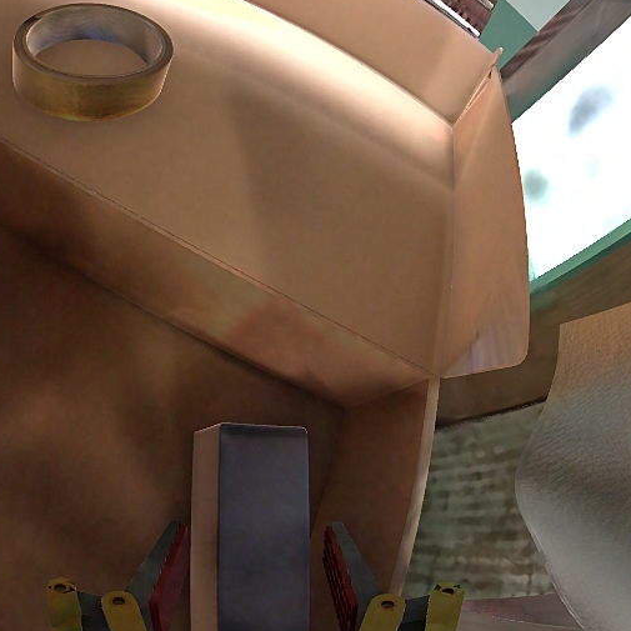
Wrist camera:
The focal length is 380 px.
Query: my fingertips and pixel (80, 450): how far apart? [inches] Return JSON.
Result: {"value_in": 3.8}
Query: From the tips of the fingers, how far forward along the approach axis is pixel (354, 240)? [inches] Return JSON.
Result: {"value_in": 1.5}
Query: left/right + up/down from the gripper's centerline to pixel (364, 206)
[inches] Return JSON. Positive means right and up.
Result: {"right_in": 2.4, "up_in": 6.5}
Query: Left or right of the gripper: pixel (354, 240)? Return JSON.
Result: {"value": "right"}
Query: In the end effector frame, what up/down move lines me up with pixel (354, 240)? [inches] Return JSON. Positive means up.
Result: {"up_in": 5.6}
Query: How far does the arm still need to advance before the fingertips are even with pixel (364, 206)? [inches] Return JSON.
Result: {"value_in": 2.0}
